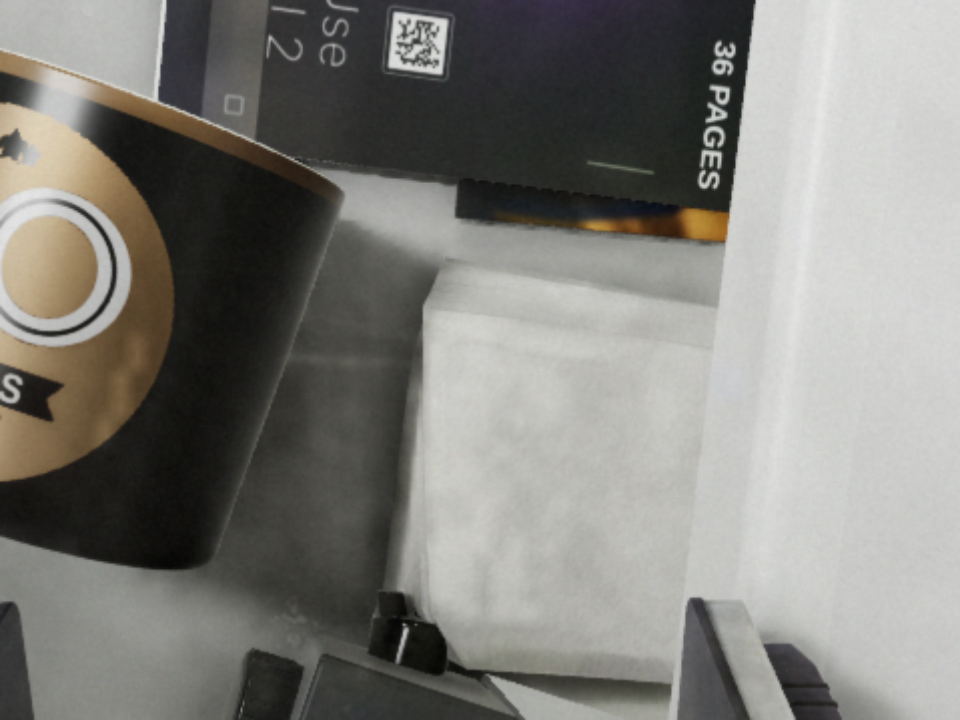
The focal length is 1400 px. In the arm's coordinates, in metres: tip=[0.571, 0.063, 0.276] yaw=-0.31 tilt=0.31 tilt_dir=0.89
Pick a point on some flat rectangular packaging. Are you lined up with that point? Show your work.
Flat rectangular packaging: pixel (512, 201)
Going straight down, the gripper lands at: (319, 487)
Gap right in the image: about 0.051 m
Gap up in the image: about 0.074 m
Image right, in the arm's axes = (cos(yaw), sin(yaw)) = (cos(-0.31), sin(-0.31)) = (0.952, -0.305)
Image up, in the arm's axes = (-sin(yaw), cos(yaw)) = (0.305, 0.952)
Move = gap right * image right + gap up * image up = 0.051 * (0.952, -0.305) + 0.074 * (0.305, 0.952) = (0.071, 0.055) m
Goal = tip + move = (0.571, 0.063) + (0.071, 0.055) = (0.642, 0.118) m
Length of the move = sqrt(0.071^2 + 0.055^2) = 0.090 m
Lined up (within 0.02 m)? 0.090 >= 0.02, so no
